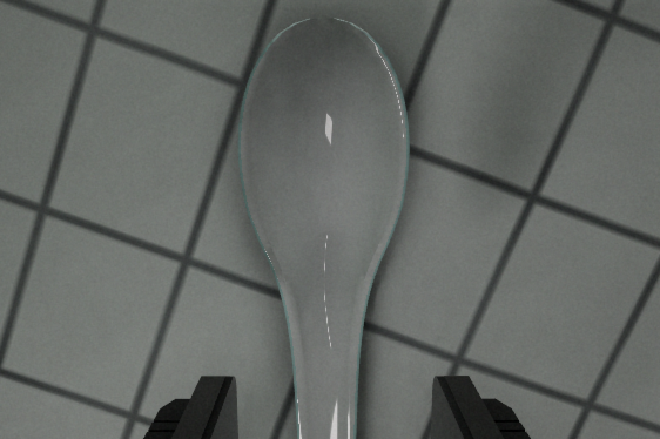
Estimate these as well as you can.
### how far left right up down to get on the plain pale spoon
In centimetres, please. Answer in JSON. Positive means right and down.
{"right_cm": -0.1, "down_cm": -3.3}

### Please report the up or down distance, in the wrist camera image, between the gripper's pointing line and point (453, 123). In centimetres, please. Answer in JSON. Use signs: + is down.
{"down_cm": -5.9}

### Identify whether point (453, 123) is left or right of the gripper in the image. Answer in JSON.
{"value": "right"}

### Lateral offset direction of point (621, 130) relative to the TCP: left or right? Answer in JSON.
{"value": "right"}

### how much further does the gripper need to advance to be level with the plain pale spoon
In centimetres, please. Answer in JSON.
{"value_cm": 5.0}

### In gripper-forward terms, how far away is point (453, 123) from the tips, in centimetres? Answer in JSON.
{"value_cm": 5.3}

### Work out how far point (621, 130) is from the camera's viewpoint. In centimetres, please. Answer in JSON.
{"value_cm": 19.1}

